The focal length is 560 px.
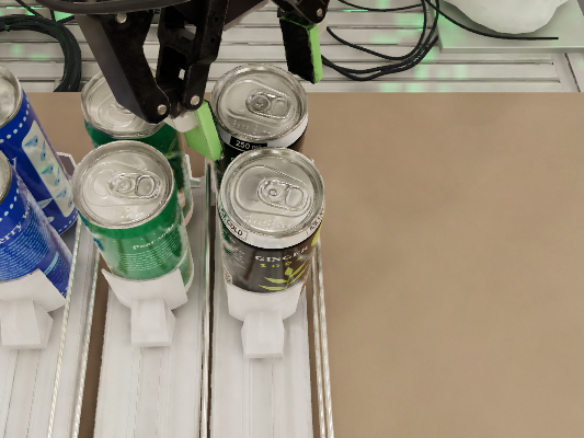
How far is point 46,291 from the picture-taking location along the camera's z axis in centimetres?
35.9

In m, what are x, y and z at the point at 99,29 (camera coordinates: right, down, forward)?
(-0.076, -0.075, 0.222)

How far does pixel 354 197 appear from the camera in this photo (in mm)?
457

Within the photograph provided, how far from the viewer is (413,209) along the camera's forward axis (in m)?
0.456

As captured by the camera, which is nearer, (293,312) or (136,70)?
(136,70)

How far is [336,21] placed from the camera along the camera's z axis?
741 millimetres

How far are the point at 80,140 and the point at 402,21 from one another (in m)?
0.475

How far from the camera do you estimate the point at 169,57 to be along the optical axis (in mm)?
274

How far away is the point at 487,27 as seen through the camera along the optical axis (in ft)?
2.429

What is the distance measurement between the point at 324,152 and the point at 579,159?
8.81 inches

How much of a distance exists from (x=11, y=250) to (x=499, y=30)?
25.34 inches

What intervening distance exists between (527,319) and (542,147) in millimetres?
163

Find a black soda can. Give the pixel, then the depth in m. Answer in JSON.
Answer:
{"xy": [265, 181], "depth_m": 0.290}

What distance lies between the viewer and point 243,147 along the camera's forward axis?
12.08 inches

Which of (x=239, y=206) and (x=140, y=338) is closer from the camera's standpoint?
(x=239, y=206)

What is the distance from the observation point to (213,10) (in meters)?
0.246

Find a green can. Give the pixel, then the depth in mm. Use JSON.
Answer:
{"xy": [134, 198], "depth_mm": 286}

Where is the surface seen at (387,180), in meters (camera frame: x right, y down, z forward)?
(0.079, -0.032, 0.467)

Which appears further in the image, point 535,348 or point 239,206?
point 535,348
